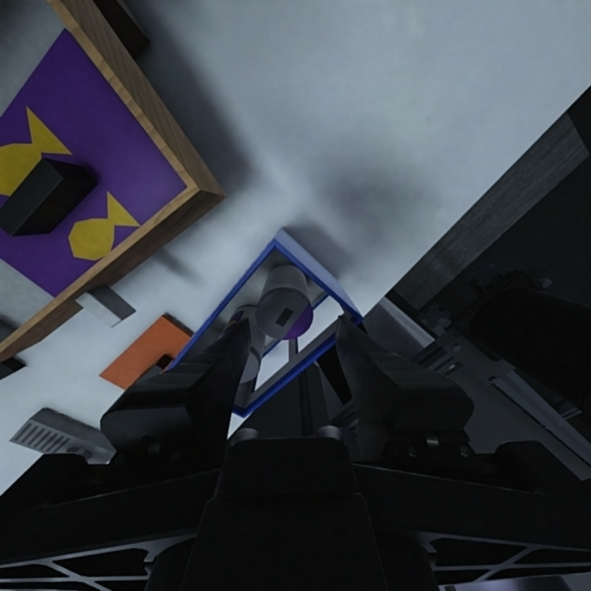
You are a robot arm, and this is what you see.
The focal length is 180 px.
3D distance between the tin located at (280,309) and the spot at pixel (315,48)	19 centimeters.
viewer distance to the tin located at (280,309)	13 centimeters.
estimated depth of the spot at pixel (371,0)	12 centimeters.
